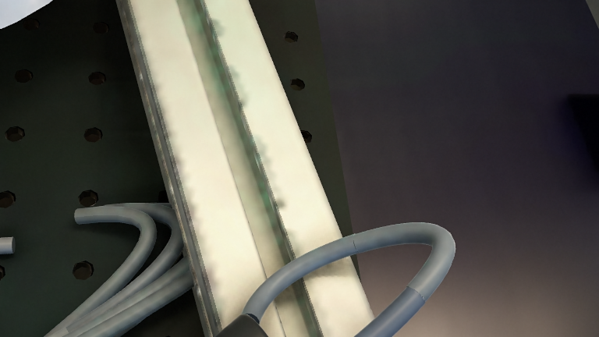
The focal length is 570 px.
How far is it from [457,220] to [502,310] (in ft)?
0.12

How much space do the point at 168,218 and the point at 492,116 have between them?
156 millimetres

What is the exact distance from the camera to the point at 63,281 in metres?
0.17

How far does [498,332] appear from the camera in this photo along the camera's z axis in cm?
20.6

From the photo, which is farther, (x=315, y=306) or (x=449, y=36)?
(x=449, y=36)

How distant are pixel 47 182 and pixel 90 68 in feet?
0.16

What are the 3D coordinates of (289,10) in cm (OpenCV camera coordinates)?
(-0.4, -6.9, 24.8)

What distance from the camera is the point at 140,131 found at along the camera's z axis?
0.20m

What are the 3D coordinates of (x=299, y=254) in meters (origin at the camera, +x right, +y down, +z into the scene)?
(0.000, 0.023, 0.151)

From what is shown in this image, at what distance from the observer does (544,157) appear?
0.25 metres

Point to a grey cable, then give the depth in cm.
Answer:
(394, 233), 13.4 cm

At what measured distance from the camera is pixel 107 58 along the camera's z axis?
21.7 cm

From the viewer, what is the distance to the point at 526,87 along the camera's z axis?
0.885 ft

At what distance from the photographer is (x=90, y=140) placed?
20.3 cm

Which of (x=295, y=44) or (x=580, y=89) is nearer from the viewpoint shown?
(x=295, y=44)

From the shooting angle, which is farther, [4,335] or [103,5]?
[103,5]

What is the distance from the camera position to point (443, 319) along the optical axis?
0.20 meters
